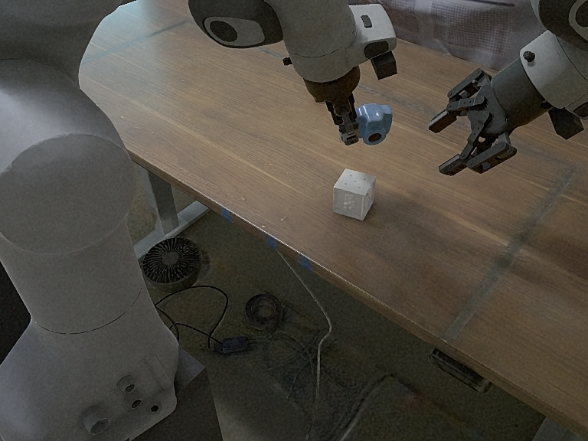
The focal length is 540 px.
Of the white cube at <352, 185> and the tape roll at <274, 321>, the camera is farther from the tape roll.
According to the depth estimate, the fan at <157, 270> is 6.1 feet from the camera.
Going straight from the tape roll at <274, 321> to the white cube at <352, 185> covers 3.3 feet.
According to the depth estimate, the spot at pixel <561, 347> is 2.2 feet from the camera.
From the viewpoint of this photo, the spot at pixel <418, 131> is 3.5 feet away.
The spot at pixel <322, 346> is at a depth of 5.6 feet.
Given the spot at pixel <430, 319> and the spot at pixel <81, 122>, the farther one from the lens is the spot at pixel <430, 319>.
